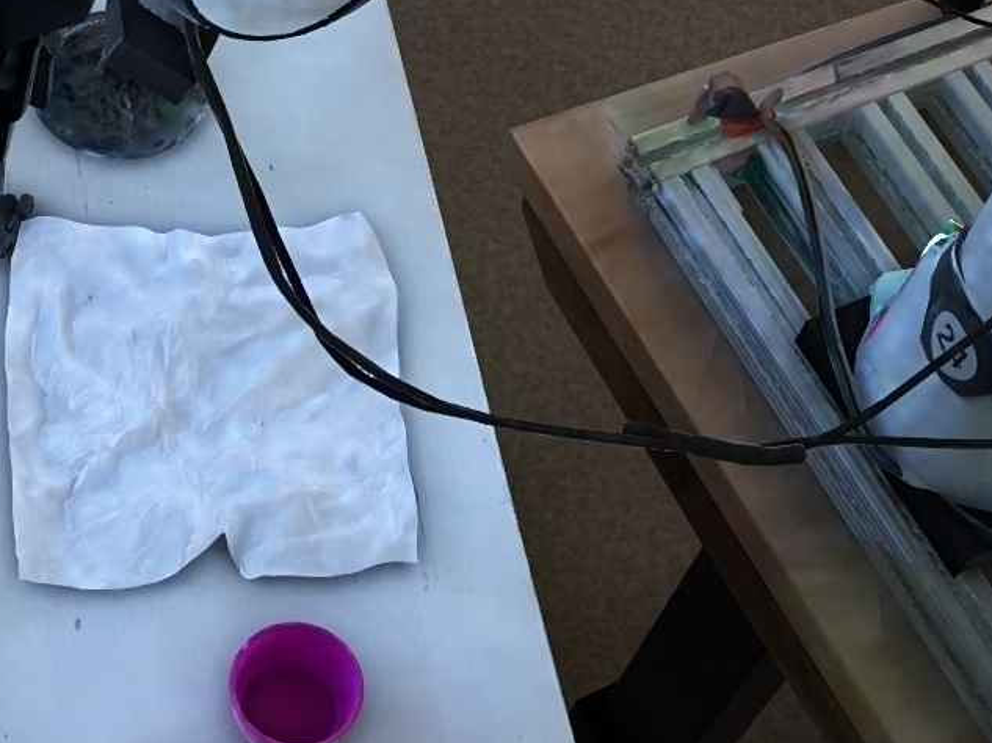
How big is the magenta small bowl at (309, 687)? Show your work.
Actual size ≈ 6.0 cm
Opposite edges: (246, 736), (342, 641)
Size in the image = √((342 - 246)² + (736 - 641)²) = 135 px
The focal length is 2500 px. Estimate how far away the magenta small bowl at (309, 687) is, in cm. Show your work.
Distance = focal length × actual size / size in the image = 2500 × 6.0 / 135 = 111.1 cm
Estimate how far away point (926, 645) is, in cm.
145.1
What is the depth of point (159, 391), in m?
1.202
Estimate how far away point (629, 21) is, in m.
2.772
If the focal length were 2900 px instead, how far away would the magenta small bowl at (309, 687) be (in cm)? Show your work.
Distance = focal length × actual size / size in the image = 2900 × 6.0 / 135 = 128.9 cm
